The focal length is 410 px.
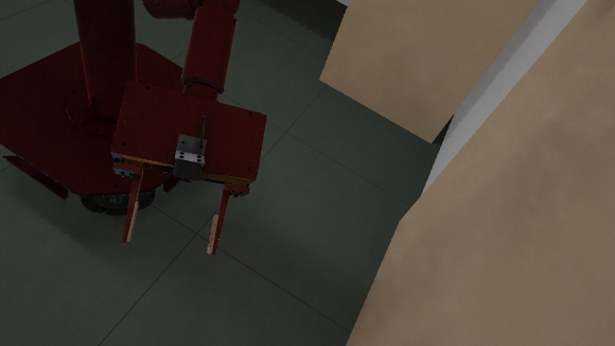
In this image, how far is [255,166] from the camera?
0.433 metres

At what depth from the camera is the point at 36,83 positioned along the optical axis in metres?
1.189

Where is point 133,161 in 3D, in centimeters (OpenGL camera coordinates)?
(-17.3, 1.1, -40.8)

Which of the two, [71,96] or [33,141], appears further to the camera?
[71,96]

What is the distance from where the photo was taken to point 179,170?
37.9 cm

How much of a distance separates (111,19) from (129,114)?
0.677 metres

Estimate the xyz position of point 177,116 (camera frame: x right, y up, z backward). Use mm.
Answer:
(-130, 57, -413)

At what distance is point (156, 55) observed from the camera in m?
1.402

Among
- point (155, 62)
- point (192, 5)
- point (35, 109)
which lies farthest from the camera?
point (155, 62)

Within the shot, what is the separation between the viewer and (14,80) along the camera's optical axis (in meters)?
1.174

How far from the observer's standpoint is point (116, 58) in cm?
102.6

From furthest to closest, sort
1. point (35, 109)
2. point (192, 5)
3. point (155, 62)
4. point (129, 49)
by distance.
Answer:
1. point (155, 62)
2. point (35, 109)
3. point (129, 49)
4. point (192, 5)

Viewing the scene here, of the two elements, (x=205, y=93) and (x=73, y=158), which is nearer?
(x=205, y=93)

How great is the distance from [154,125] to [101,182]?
0.758 metres

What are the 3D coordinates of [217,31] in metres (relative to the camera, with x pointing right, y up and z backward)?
(-0.096, 0.151, -0.439)

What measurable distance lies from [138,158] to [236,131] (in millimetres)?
100

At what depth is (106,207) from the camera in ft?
3.946

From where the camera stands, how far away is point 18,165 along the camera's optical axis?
3.603ft

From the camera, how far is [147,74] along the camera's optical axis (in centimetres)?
133.5

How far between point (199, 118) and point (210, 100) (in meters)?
0.025

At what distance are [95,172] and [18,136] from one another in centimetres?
22.2

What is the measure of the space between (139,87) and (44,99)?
37.90 inches

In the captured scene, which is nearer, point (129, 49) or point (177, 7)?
point (177, 7)
